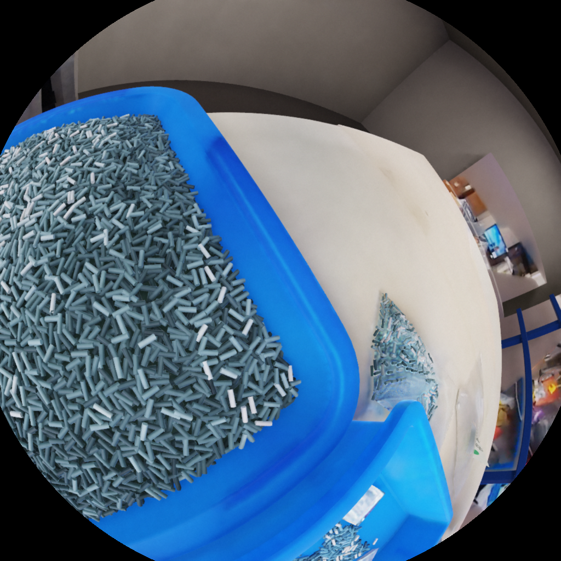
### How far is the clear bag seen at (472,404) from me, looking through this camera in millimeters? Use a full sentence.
The camera is separated from the clear bag seen at (472,404) by 227 millimeters.

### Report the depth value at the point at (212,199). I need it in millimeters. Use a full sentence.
From where the picture was taken, the point at (212,199) is about 113 millimeters away.

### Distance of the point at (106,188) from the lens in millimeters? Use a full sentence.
The camera sees the point at (106,188) at a depth of 84 millimeters.

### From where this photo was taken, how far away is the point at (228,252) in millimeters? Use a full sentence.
In camera coordinates, the point at (228,252) has a depth of 113 millimeters.

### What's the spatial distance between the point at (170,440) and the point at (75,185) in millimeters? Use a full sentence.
The estimated distance from the point at (75,185) to the point at (170,440) is 141 millimeters.

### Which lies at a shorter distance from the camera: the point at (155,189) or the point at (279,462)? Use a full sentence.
Looking at the point at (155,189) and the point at (279,462), the camera sits closer to the point at (279,462).

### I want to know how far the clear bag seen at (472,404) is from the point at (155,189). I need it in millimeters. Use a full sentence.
distance from the clear bag seen at (472,404) to the point at (155,189) is roughly 529 millimeters

